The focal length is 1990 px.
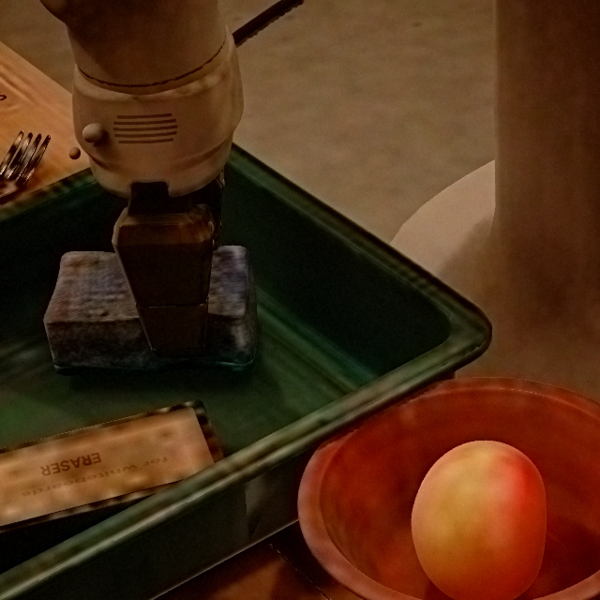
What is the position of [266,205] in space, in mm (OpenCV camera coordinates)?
(-19, -53, 1112)

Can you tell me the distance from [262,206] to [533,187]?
0.256 metres

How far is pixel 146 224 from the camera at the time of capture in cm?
100.8

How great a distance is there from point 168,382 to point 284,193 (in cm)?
12.2

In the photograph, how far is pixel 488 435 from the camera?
0.963m

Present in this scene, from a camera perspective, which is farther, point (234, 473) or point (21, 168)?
point (21, 168)

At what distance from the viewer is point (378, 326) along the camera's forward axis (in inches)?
41.76

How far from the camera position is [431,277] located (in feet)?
3.359

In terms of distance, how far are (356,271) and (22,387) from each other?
0.196 m

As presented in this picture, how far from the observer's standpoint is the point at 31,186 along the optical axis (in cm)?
126.6

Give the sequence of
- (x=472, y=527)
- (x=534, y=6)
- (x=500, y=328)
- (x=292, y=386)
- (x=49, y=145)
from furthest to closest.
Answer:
1. (x=500, y=328)
2. (x=49, y=145)
3. (x=534, y=6)
4. (x=292, y=386)
5. (x=472, y=527)

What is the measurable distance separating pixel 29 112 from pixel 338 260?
355 millimetres

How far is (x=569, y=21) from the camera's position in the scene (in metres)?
1.210

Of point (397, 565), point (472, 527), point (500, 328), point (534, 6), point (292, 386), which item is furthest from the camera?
point (500, 328)

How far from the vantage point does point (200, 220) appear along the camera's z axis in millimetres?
1009

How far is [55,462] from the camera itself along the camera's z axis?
38.97 inches

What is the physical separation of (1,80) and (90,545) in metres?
0.571

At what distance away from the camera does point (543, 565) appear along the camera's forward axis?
94.1 cm

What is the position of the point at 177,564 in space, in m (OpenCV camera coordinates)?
(-0.058, 0.125, 0.942)

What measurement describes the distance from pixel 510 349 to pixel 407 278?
1.232 feet

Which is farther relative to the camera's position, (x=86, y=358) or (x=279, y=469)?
(x=86, y=358)

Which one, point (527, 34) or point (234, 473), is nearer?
point (234, 473)

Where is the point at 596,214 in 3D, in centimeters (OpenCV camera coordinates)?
(19.2, -5.5, 128.5)
